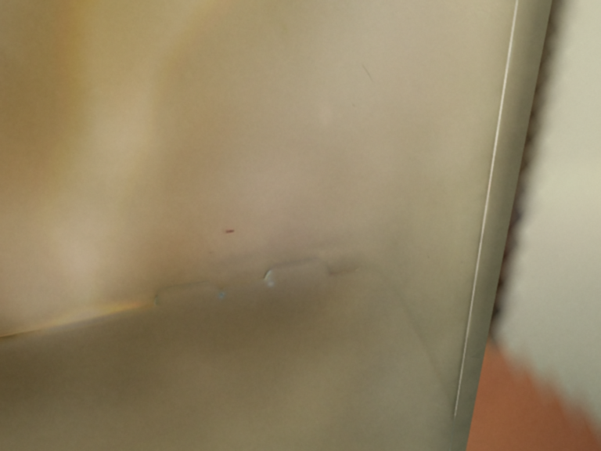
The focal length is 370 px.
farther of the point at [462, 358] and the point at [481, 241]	The point at [462, 358].
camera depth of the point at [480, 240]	23 inches.
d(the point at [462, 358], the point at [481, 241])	10 inches.
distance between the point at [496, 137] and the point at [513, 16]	6 inches.
